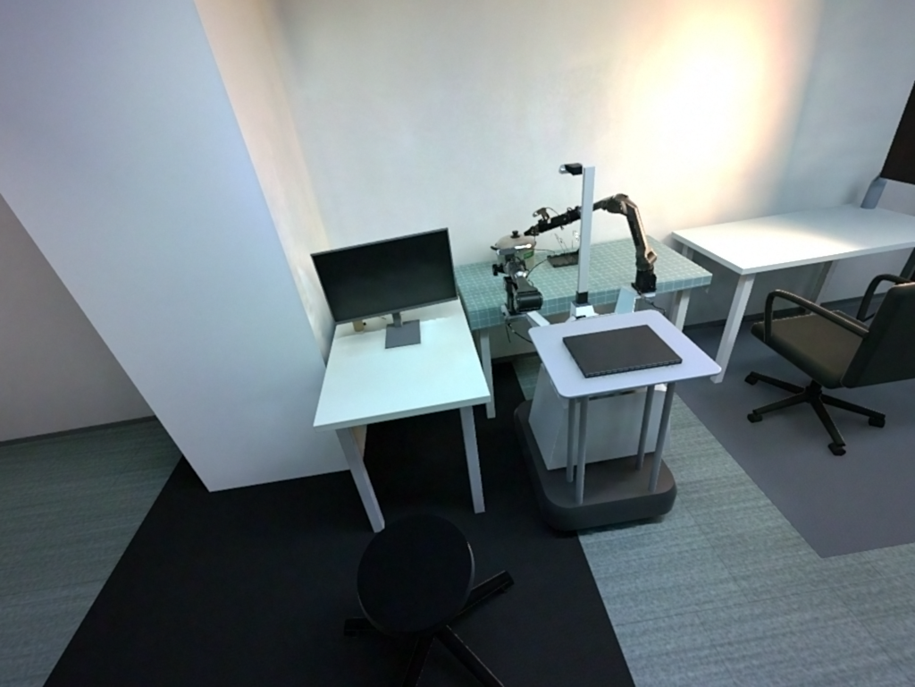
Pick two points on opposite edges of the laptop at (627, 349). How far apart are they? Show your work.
Actual size ~ 32.6 cm
Edge pixels: (572, 358), (667, 343)
Apparent size = sqrt((667 - 572)**2 + (358 - 343)**2) = 96 px
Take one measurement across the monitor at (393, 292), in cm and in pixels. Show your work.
Actual size ~ 53.8 cm
Edge pixels: (328, 305), (455, 281)
Apparent size = sqrt((455 - 328)**2 + (305 - 281)**2) = 129 px
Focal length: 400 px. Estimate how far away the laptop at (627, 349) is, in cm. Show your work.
Distance = focal length * actual size / apparent size = 400 * 32.6 / 96 = 135.8 cm
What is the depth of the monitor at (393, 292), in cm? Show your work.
Distance = focal length * actual size / apparent size = 400 * 53.8 / 129 = 166.8 cm
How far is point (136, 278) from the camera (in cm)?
148.0
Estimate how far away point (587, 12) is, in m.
1.81
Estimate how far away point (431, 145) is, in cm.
201.7
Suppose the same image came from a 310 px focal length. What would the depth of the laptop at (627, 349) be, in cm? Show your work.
Distance = focal length * actual size / apparent size = 310 * 32.6 / 96 = 105.3 cm
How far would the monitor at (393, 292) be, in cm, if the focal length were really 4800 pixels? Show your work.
Distance = focal length * actual size / apparent size = 4800 * 53.8 / 129 = 2001.9 cm
